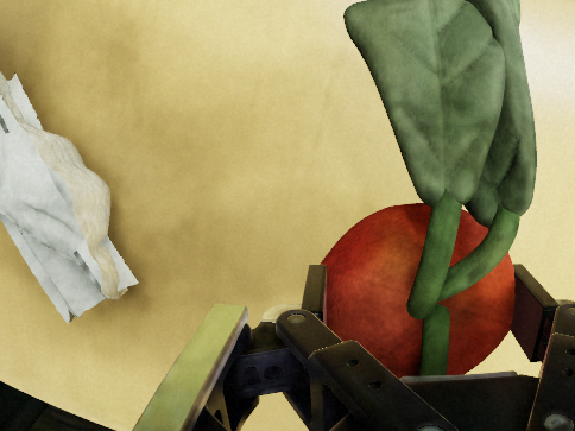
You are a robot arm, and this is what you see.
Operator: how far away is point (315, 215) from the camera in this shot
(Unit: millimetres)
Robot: 282 mm.
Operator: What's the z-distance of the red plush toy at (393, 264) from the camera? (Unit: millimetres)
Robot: 135 mm.
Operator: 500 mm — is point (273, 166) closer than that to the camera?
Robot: Yes.
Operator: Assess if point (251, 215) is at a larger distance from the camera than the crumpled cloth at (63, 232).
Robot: Yes.
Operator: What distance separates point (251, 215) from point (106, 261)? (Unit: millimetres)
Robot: 102 mm.
